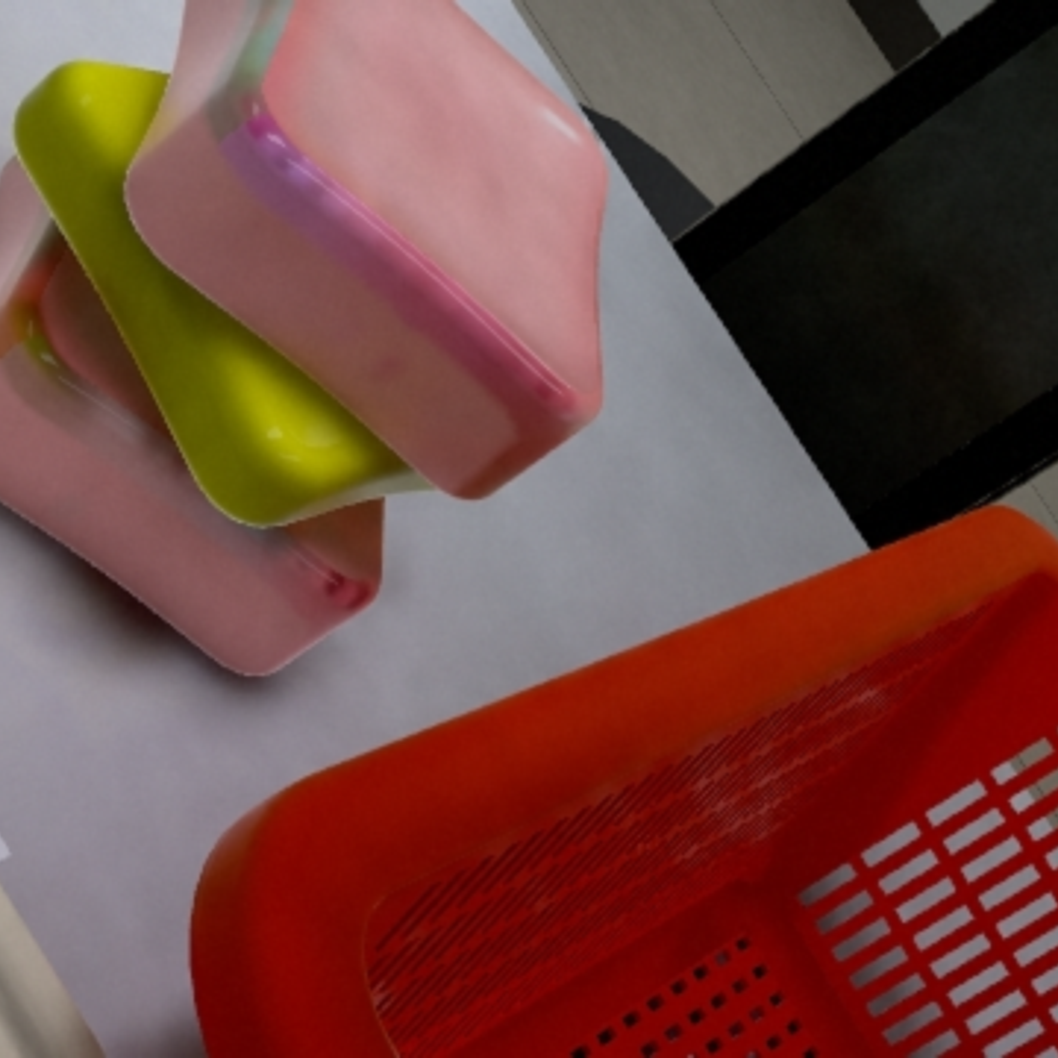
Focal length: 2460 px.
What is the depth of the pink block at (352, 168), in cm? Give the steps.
Real size: about 9.9 cm
Opposite edges: (179, 25), (602, 374)
Size in the image = sqrt((602 - 179)^2 + (374 - 25)^2) = 548 px
Distance from the camera = focal length * real size / size in the image = 2460 * 9.9 / 548 = 44.4 cm
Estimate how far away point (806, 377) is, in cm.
90.2
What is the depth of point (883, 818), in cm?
55.1
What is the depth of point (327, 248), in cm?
40.5
